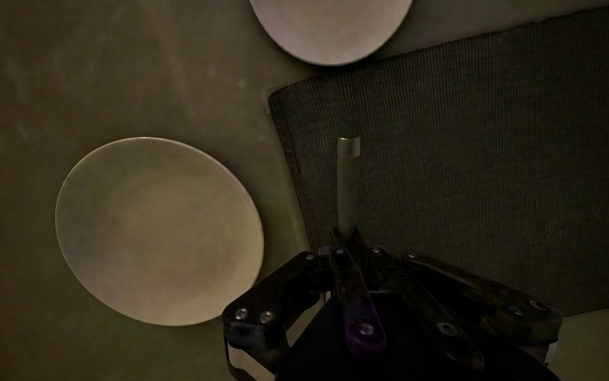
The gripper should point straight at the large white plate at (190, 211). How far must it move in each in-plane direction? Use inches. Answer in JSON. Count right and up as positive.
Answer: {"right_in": -5.8, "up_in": 0.4}
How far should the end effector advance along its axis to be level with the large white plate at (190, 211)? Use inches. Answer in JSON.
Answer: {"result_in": 1.6}
